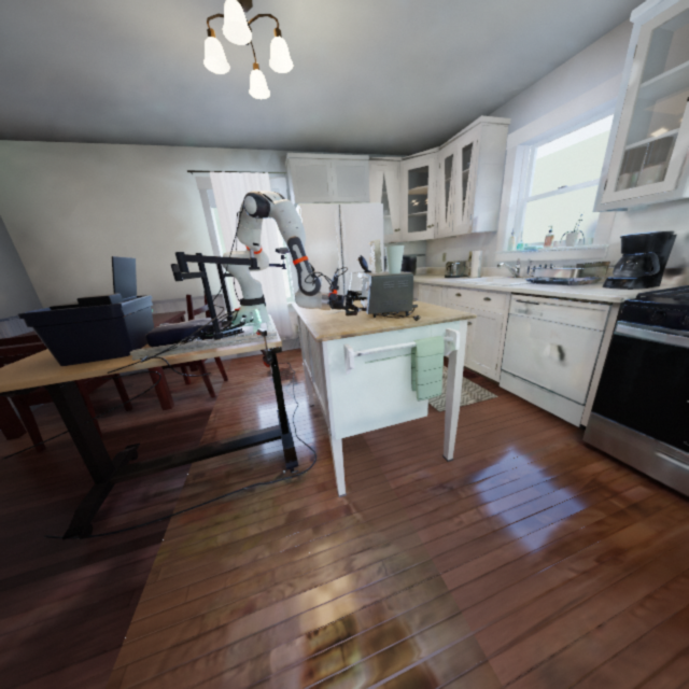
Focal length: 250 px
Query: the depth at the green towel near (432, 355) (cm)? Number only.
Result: 113
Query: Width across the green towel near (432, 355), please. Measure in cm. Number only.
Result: 14
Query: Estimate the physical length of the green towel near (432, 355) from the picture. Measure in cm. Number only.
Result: 30
